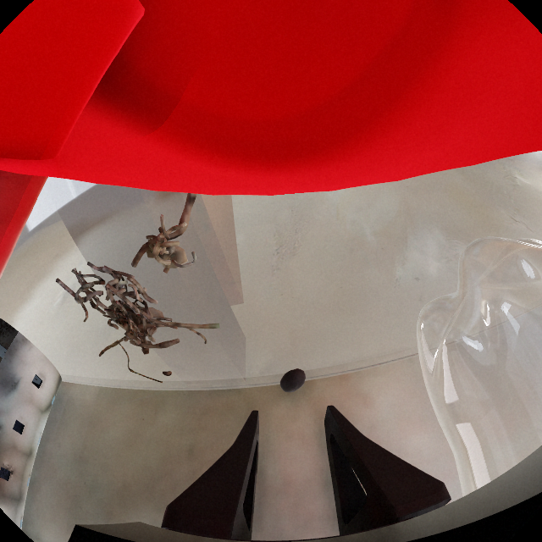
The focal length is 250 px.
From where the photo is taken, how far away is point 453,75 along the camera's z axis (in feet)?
0.116

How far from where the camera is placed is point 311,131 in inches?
2.50

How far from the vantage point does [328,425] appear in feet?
0.347

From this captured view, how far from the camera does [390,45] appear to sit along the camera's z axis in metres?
0.047

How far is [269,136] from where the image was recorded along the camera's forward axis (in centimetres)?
6.5

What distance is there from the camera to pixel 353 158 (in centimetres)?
5.1

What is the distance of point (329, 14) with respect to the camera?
41 mm

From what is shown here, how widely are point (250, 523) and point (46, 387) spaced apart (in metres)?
0.181

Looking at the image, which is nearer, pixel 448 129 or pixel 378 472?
pixel 448 129

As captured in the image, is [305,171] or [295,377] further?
[295,377]

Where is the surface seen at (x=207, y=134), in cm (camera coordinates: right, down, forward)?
(-1.8, -3.9, 6.2)

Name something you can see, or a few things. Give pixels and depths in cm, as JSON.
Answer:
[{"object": "small stone", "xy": [286, 384], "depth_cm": 13.1}]

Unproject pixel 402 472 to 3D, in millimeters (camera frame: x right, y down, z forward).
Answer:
(41, 62, 51)

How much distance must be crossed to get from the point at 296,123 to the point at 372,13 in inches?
1.79

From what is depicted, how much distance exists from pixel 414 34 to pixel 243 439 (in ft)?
0.517

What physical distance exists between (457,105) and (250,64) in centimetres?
5.2

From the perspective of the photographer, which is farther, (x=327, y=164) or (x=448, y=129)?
(x=327, y=164)

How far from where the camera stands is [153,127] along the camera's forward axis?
2.16 inches
